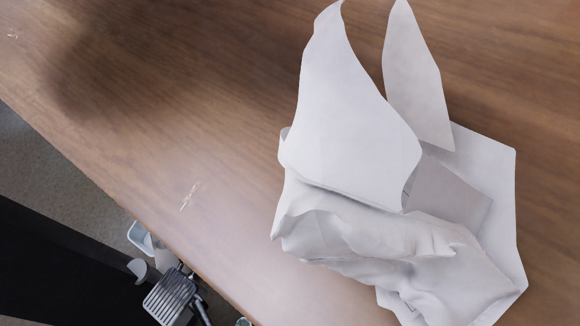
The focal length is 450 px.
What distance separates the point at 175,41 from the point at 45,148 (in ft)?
5.029

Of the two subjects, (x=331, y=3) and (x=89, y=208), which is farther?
(x=89, y=208)

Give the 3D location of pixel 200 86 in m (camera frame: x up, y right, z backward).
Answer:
(0.069, -0.081, -0.407)

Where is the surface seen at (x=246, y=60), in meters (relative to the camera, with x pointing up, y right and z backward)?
(0.091, -0.039, -0.405)

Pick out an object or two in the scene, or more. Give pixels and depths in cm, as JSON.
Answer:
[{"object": "crumpled white paper", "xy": [350, 157], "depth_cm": 21.7}]

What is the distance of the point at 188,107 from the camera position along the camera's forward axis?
1.310 ft

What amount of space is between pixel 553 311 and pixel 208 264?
216 mm

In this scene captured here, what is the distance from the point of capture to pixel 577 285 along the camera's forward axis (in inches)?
9.81

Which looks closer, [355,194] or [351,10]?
[355,194]

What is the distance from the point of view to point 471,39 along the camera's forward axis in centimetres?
34.4

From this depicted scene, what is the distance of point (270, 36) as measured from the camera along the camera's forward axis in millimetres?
410

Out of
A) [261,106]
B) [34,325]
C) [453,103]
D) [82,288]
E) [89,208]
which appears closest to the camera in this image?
[453,103]

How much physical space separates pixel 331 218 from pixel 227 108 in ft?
0.670

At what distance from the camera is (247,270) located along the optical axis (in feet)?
1.022

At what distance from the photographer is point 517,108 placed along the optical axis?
30.7 cm

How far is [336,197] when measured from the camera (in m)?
0.219

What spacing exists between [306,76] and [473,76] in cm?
16.2

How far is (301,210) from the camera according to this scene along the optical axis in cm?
20.7
